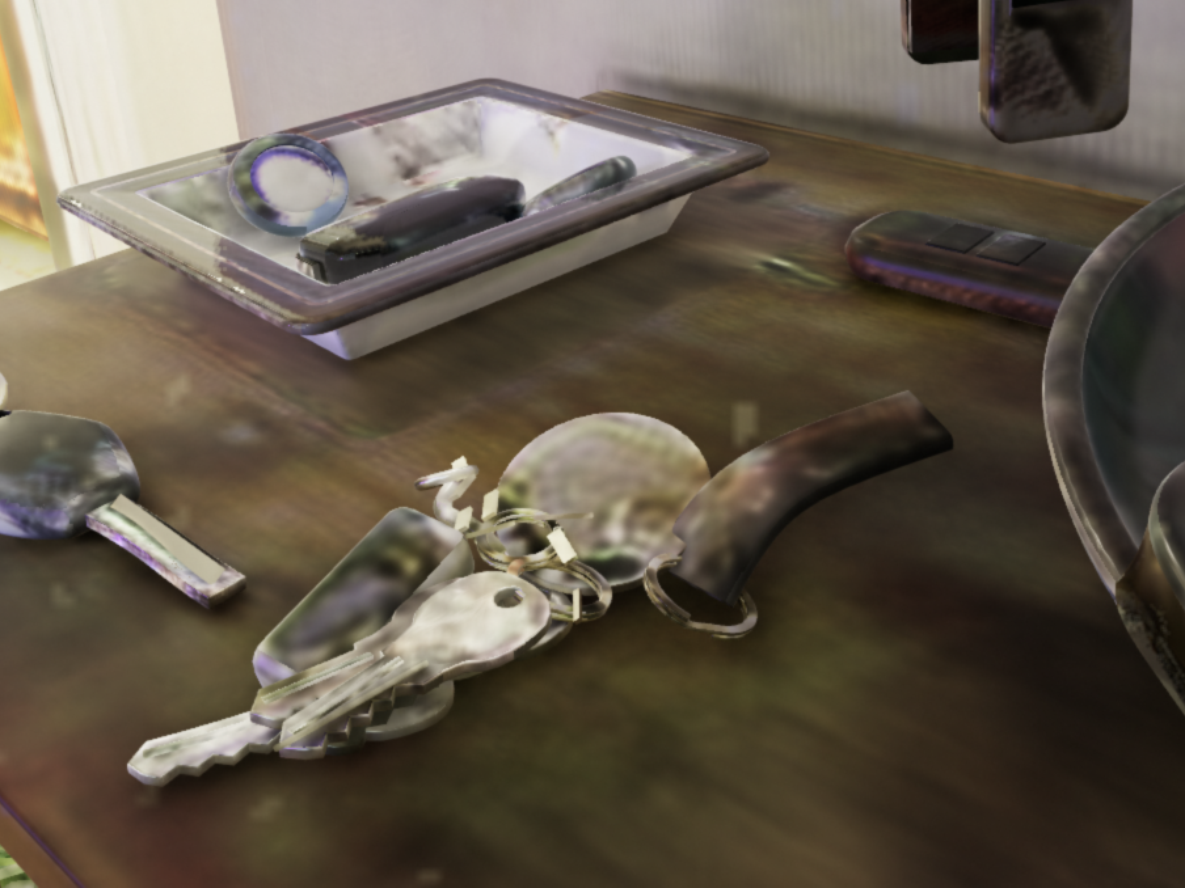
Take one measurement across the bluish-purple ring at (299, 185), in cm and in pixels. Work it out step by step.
Actual size ≈ 3.6 cm
Edge pixels: (228, 185), (348, 185)
Apparent size = 348 - 228 = 120 px
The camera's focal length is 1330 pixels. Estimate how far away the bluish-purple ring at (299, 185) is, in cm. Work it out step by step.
Distance = focal length * actual size / apparent size = 1330 * 3.6 / 120 = 39.9 cm
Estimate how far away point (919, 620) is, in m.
0.238
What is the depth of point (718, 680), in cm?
22.5
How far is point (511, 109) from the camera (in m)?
0.463
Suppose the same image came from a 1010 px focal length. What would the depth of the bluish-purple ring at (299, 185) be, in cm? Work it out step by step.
Distance = focal length * actual size / apparent size = 1010 * 3.6 / 120 = 30.3 cm
